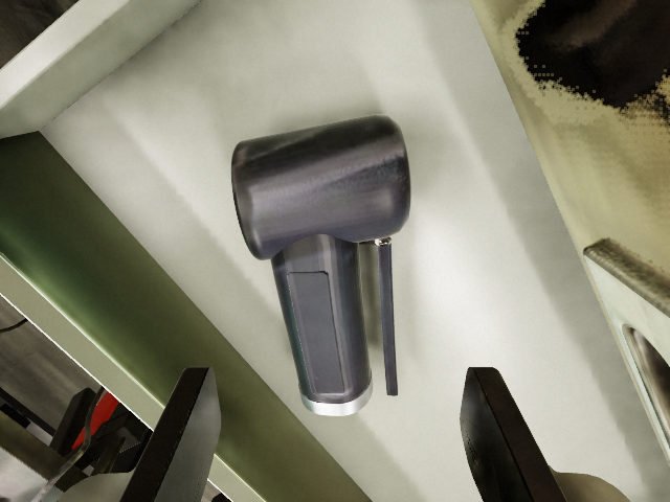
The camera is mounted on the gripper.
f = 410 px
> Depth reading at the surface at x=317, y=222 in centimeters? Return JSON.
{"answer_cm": 18.2}
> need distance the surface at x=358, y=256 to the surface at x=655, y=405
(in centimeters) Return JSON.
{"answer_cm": 13.6}
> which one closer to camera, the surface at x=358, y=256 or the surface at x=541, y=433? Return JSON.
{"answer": "surface at x=358, y=256"}
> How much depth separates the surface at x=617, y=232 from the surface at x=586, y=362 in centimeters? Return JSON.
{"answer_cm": 17.0}
